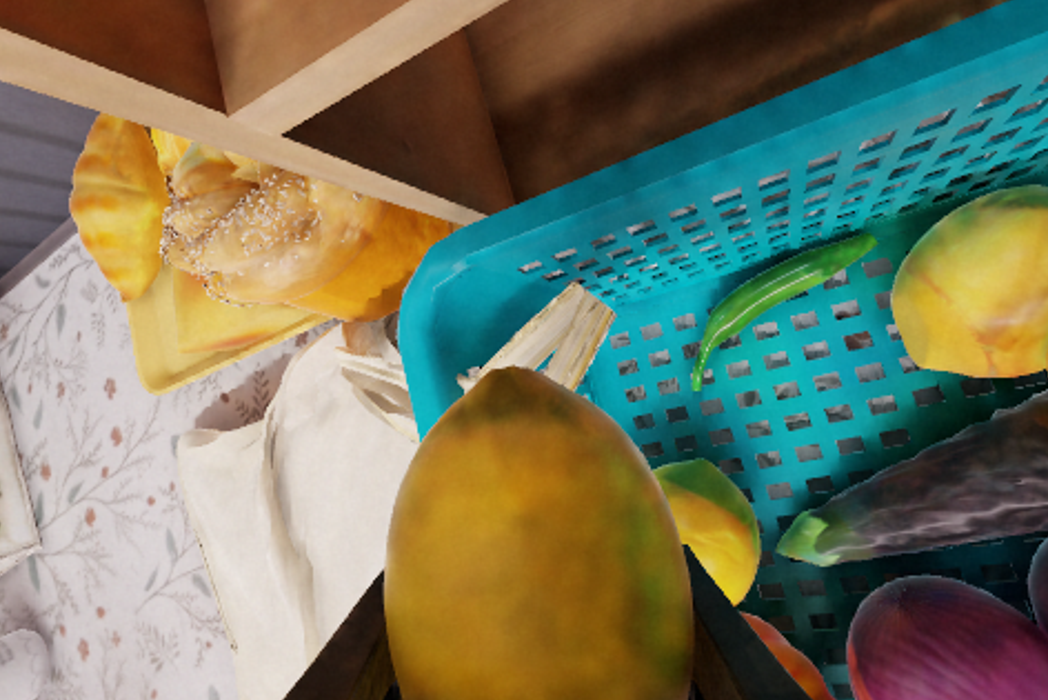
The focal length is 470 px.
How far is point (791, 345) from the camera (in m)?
0.21
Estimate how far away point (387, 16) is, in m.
0.09
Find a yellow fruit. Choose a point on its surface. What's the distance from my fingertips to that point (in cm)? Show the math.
Where the fingertips would meet: at (541, 564), depth ≈ 9.2 cm
Yellow fruit: at (480, 610), depth ≈ 5.7 cm
Forward = object depth - fingertip depth = 5.7 - 9.2 = -3.5 cm
Right of the fingertips ≈ -0.7 cm
Down from the fingertips ≈ -1.5 cm
Total distance = √(forward² + right² + down²) = √((-3.5)² + (-0.7)² + (-1.5)²) = 3.9 cm
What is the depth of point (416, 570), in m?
0.06
